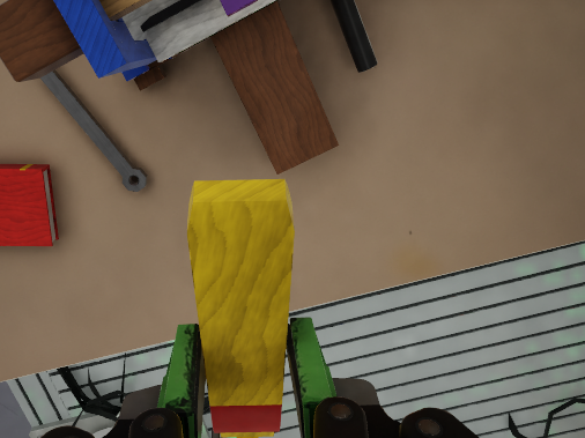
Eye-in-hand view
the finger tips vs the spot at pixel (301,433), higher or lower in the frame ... higher
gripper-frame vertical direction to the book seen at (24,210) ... down
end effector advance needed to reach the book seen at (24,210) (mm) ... 269
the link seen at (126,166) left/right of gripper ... left
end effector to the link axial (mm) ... 280
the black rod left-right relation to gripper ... right
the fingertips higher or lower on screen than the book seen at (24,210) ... lower
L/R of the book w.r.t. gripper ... left
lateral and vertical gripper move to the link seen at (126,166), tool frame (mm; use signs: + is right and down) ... -97, 24
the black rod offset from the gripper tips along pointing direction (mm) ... 254
